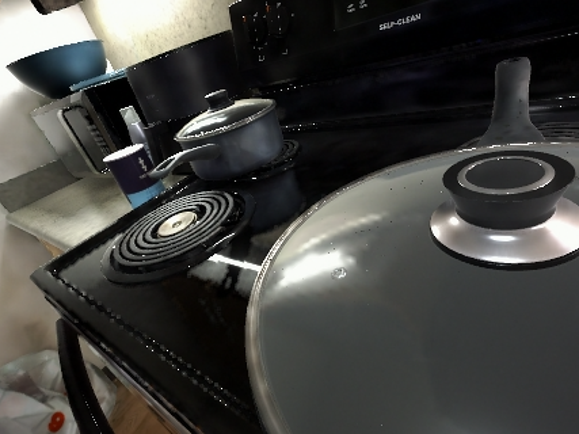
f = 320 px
Tell me if the black oven at pixel <68, 337> is nearer to the camera than 30cm.
No
please estimate depth for the glass lid at pixel <210, 124>
About 51.4cm.
What depth does the camera see the dark pot at pixel <221, 153> at?
Close to 51.9cm.
